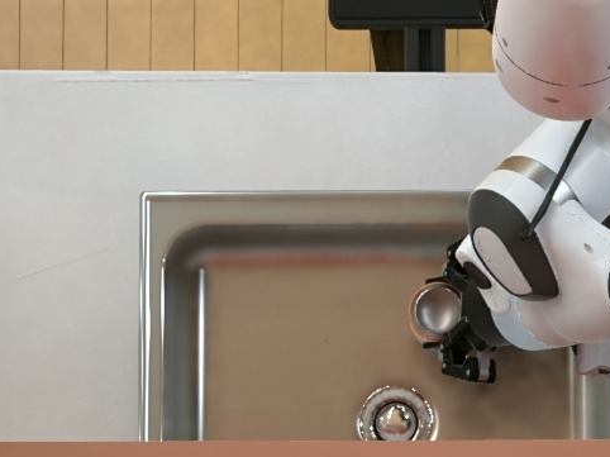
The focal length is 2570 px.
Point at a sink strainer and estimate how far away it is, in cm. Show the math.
Position in the image: (390, 418)
Edges: (373, 420), (418, 420)
Apparent size = 418 - 373 = 45 px
True size ~ 4.5 cm
Depth = focal length * true size / apparent size = 2570 * 4.5 / 45 = 257.0 cm
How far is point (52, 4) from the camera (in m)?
3.356
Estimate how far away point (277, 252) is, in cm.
255.5
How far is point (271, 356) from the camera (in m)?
2.553
